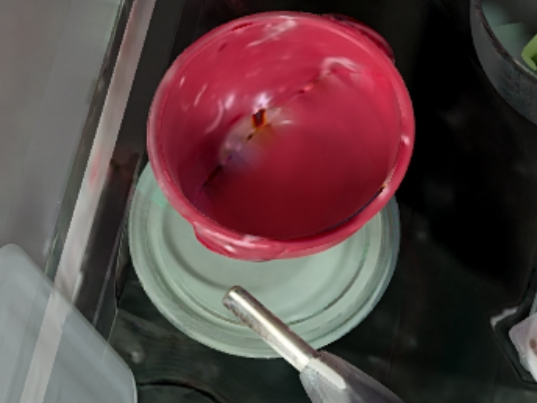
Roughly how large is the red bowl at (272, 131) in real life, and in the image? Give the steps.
True size ≈ 17.3 cm
Edge pixels: (154, 177), (408, 92)
Size in the image = √((408 − 154)² + (177 − 92)²) = 268 px
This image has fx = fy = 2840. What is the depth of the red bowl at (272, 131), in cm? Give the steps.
Depth = focal length × true size ÷ size in the image = 2840 × 17.3 ÷ 268 = 183.3 cm
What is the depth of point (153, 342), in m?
1.947
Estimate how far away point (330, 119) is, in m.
1.947
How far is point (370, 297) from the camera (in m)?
1.907
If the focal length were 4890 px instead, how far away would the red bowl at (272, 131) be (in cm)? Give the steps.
Depth = focal length × true size ÷ size in the image = 4890 × 17.3 ÷ 268 = 315.7 cm
